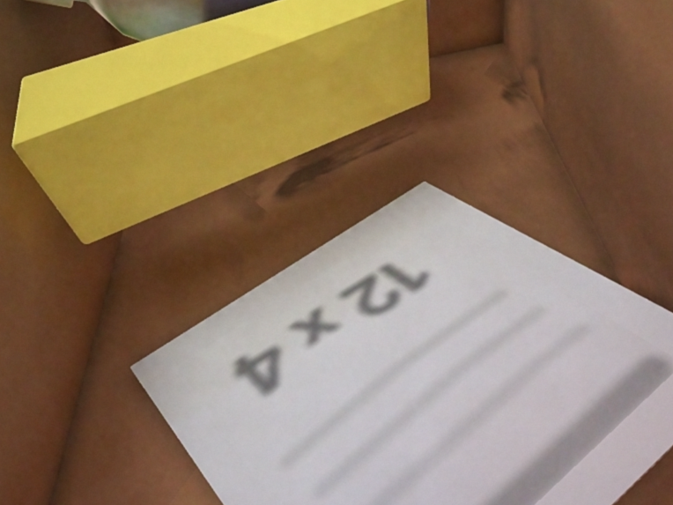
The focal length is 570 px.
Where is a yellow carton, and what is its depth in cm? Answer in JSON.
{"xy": [361, 60], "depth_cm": 22.0}
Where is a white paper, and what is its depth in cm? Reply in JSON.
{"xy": [400, 360], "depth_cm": 18.8}
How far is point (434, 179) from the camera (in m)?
0.276
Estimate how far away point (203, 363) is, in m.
0.217
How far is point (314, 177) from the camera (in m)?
0.292
